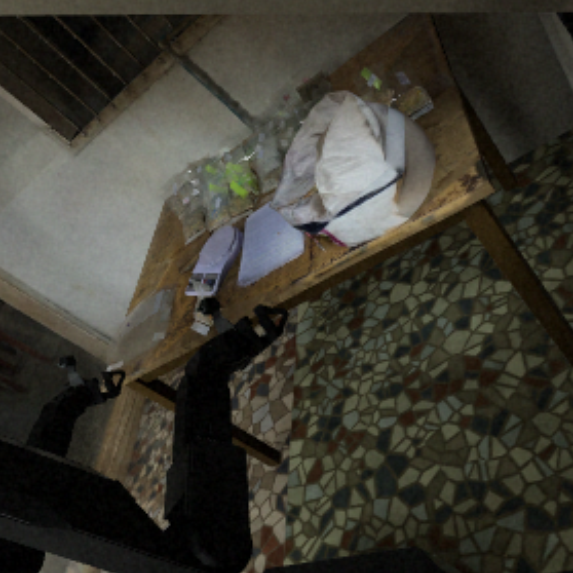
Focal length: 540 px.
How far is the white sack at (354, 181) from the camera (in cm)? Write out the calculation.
Real size: about 30.2 cm
Endpoints: (332, 240), (383, 105)
Apparent size = sqrt((383 - 332)^2 + (240 - 105)^2) = 144 px
Distance from the camera = focal length * real size / apparent size = 540 * 30.2 / 144 = 113.2 cm
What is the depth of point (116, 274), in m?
2.75
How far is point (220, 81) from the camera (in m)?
1.96
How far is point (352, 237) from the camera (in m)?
1.20
